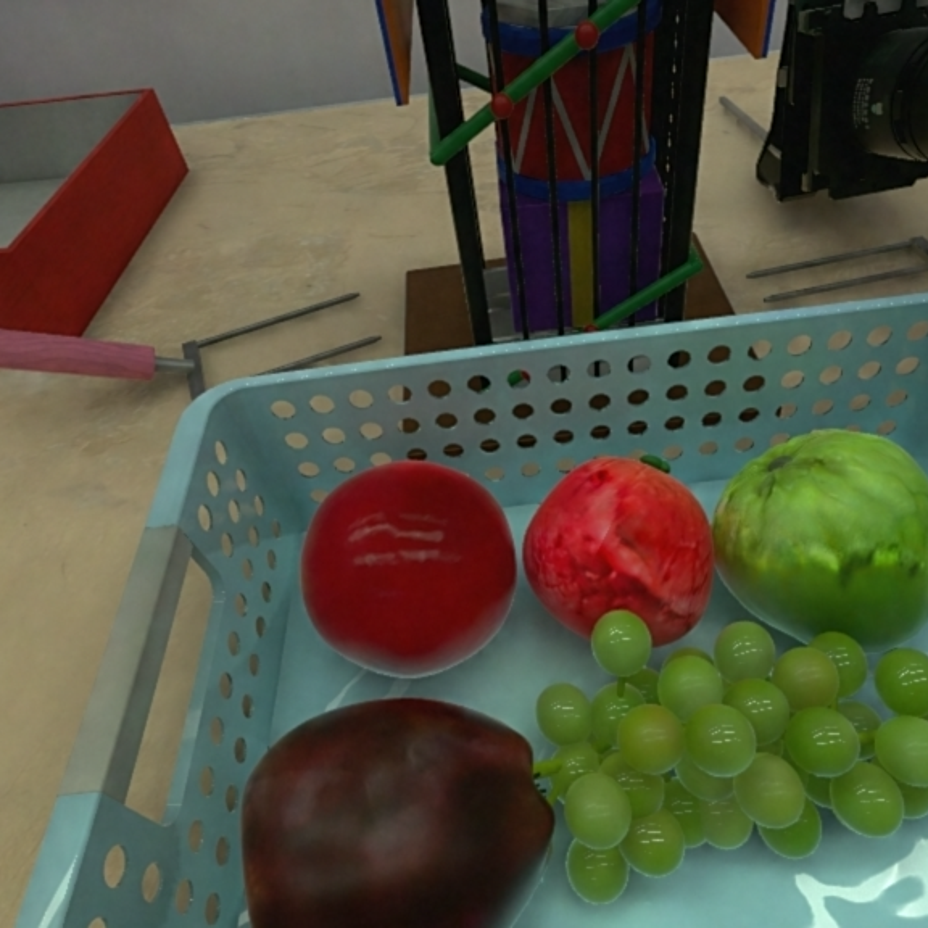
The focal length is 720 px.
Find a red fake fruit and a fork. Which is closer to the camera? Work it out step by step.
Red fake fruit: pixel (654, 542), depth ~ 22.0 cm
Fork: pixel (37, 347), depth ~ 35.4 cm
Compare the depths: 22.0 < 35.4
Answer: red fake fruit
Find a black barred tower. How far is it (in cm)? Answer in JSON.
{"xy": [432, 316], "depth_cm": 39.9}
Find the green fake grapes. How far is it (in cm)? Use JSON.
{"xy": [759, 746], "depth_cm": 20.9}
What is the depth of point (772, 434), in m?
0.294
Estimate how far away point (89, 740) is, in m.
0.176
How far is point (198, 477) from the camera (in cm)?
23.7
